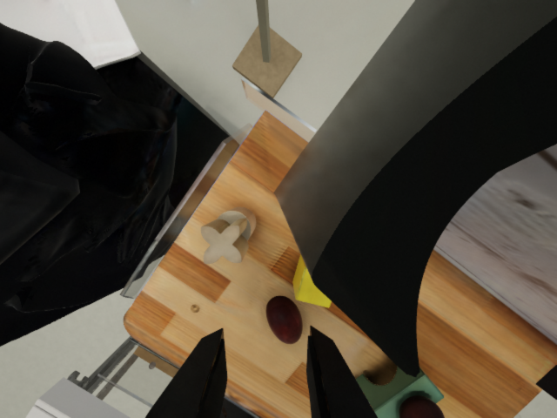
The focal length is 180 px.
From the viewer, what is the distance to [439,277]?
0.559 ft

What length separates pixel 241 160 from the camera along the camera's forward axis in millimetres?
158

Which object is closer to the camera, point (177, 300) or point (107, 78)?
point (177, 300)

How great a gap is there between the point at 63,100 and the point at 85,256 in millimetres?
161

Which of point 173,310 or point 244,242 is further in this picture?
point 173,310

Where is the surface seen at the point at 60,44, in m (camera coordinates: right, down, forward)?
(-0.217, -0.163, 0.176)

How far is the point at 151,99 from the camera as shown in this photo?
24.1 centimetres

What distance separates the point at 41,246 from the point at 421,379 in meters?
0.342

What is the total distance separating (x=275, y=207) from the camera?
163mm

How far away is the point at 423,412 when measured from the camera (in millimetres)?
136

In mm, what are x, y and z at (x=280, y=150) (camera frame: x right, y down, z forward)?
(2, -52, 157)

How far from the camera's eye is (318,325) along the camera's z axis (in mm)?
176

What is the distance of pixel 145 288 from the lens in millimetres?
171

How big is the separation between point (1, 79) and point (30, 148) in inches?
1.84

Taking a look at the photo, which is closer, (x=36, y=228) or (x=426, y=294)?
(x=36, y=228)

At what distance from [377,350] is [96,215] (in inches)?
12.82

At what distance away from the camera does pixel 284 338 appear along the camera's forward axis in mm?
161
